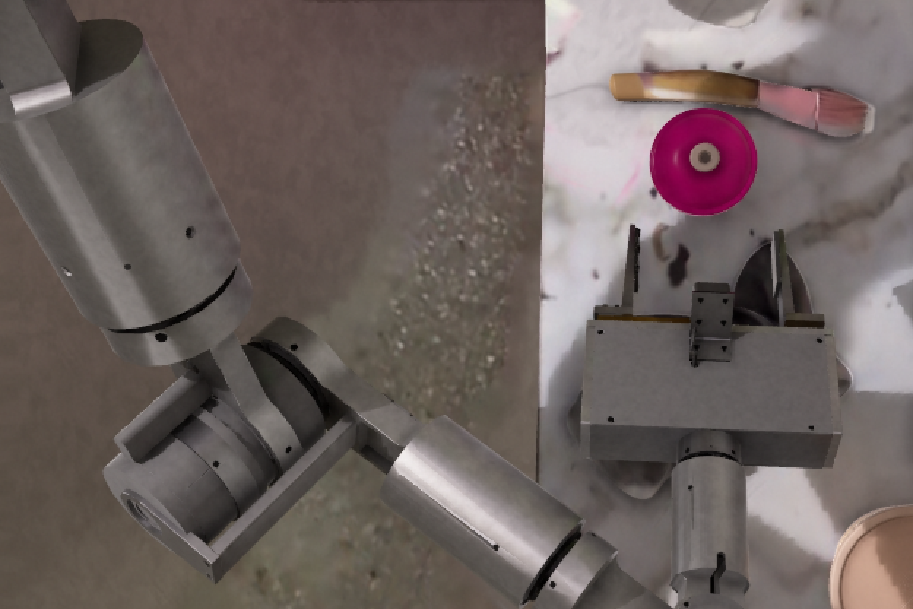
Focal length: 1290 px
### the magenta lid seen at 717,173 how wide
Reply in plain English.
Measured across, the magenta lid seen at 717,173 comes to 7.8 centimetres.

### camera to the pink pastry brush seen at 834,108 distance pls
Reply in plain English.
From the lens, the pink pastry brush seen at 834,108 is about 103.1 centimetres away.

### How far does the magenta lid seen at 717,173 lie from the point of view of this shot? Reply in plain English.
Seen from the camera, the magenta lid seen at 717,173 lies at a depth of 91.8 centimetres.

### Let me check the distance from the magenta lid seen at 717,173 to the pink pastry brush seen at 834,108. Reply in plain English.
The Euclidean distance from the magenta lid seen at 717,173 to the pink pastry brush seen at 834,108 measures 16.8 centimetres.

